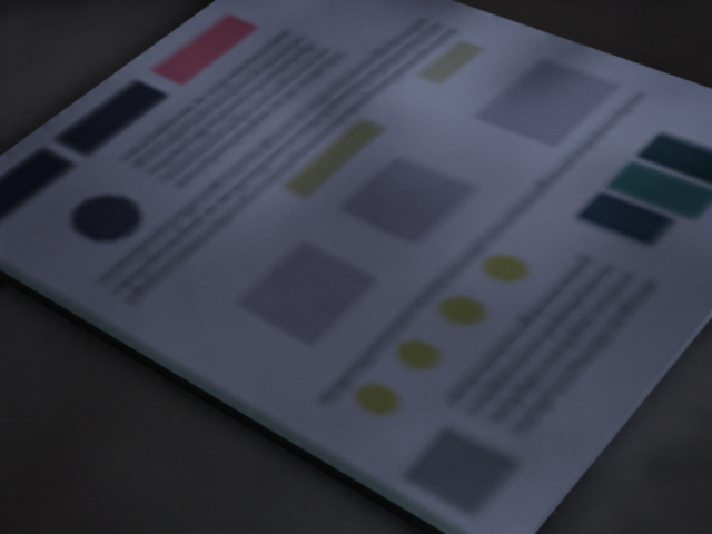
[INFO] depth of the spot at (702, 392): 27 centimetres
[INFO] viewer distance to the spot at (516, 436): 26 centimetres
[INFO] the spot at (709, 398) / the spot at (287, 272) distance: 8 centimetres
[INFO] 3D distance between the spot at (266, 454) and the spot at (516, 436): 4 centimetres
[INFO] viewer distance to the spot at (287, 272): 29 centimetres
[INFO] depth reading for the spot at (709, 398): 27 centimetres
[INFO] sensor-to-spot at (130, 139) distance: 32 centimetres
